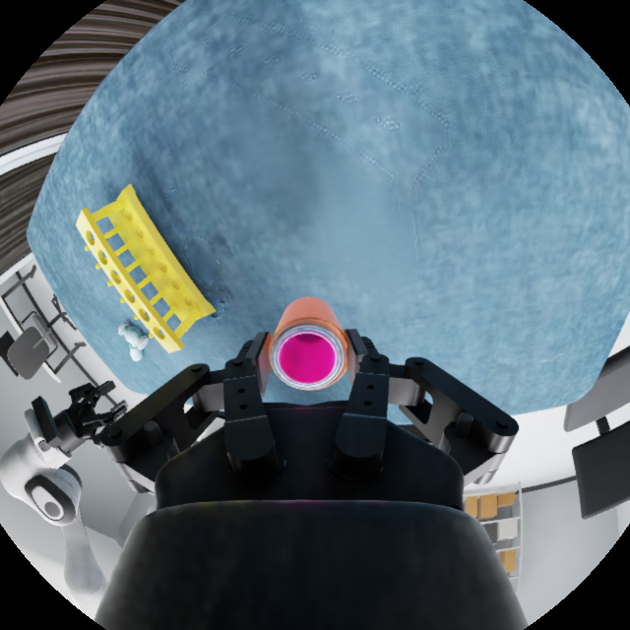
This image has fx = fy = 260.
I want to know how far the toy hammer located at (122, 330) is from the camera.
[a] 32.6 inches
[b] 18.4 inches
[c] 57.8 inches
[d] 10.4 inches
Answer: [b] 18.4 inches
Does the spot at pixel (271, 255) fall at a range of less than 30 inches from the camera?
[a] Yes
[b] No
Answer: [a] Yes
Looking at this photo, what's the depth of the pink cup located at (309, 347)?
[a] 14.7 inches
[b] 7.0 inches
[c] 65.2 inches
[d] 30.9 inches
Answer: [b] 7.0 inches
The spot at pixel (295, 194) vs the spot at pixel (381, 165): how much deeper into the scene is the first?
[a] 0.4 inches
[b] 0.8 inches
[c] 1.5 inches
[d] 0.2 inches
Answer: [c] 1.5 inches
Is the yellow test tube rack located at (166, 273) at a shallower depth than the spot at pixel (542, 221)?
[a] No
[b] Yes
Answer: [a] No
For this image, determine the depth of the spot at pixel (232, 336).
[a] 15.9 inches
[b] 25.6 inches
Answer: [a] 15.9 inches
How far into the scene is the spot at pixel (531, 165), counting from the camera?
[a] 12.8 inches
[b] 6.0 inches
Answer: [b] 6.0 inches
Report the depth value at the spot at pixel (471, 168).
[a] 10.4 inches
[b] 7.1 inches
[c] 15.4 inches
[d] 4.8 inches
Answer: [b] 7.1 inches
